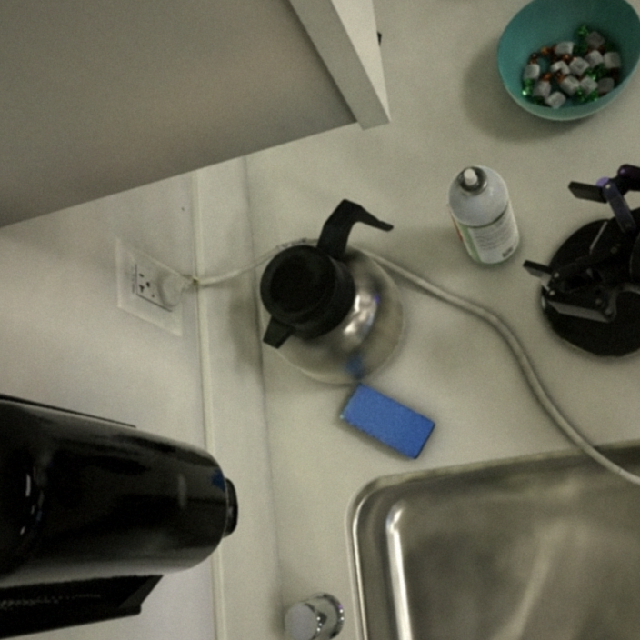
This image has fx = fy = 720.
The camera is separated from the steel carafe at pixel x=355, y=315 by 32.1 inches.
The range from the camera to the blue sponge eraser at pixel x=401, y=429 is 34.0 inches.
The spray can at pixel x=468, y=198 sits 29.6 inches from the camera.
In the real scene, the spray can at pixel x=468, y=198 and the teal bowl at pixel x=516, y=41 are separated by 12.4 inches, point to point.
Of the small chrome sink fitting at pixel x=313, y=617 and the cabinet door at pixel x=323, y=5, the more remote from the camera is the small chrome sink fitting.
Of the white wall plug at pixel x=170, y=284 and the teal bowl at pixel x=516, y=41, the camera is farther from the teal bowl.
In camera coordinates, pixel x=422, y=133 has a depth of 38.9 inches.
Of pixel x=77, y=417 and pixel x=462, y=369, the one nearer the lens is pixel x=77, y=417.
